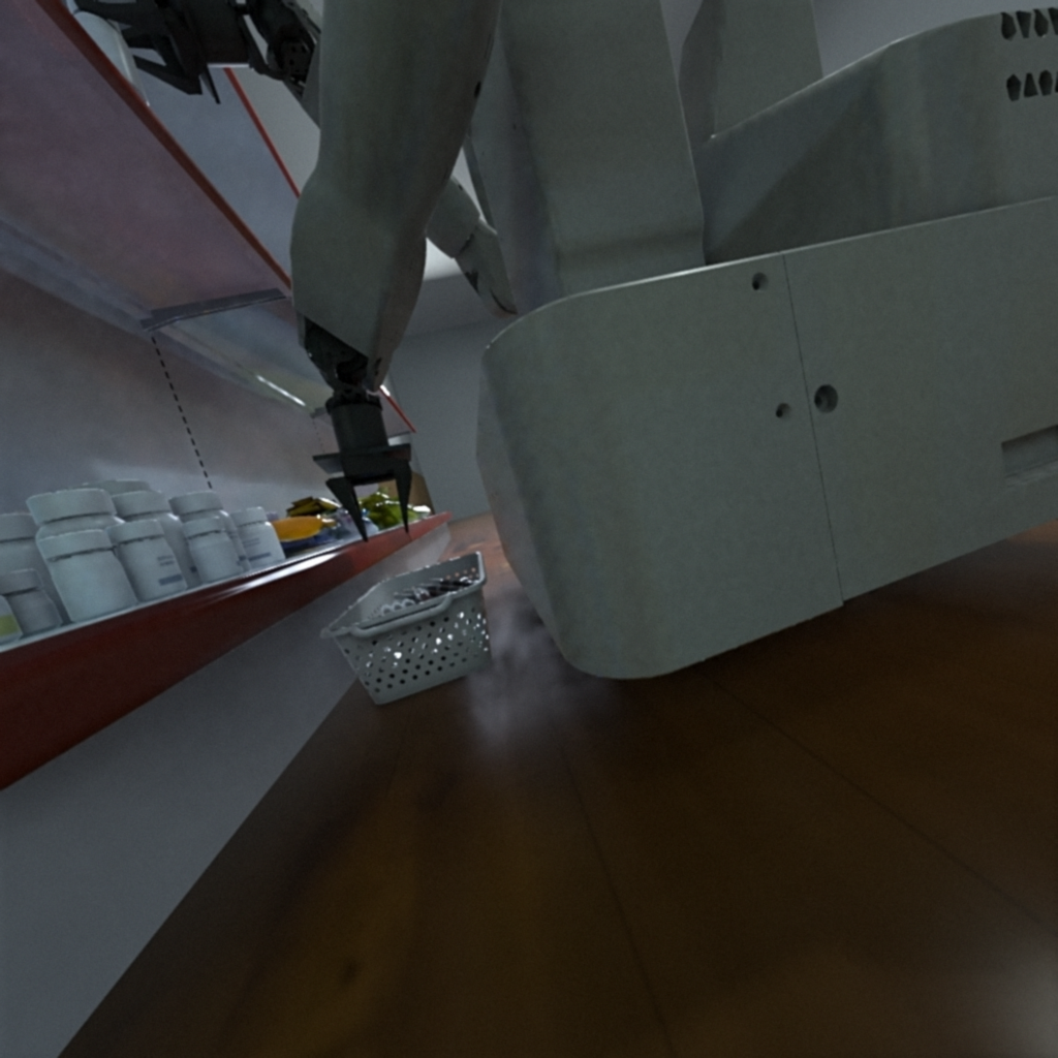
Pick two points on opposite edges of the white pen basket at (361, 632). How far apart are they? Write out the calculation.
Real size ≈ 14.9 cm
Opposite edges: (345, 655), (485, 606)
Apparent size = √((485 - 345)² + (655 - 606)²) = 148 px
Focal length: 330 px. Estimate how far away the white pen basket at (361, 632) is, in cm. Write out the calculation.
Distance from the camera = focal length × real size / apparent size = 330 × 14.9 / 148 = 33.2 cm
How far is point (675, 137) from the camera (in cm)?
30.8
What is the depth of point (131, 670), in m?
0.156
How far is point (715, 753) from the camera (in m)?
0.196
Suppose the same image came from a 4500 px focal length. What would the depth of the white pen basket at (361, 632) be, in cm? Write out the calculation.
Distance from the camera = focal length × real size / apparent size = 4500 × 14.9 / 148 = 453.0 cm
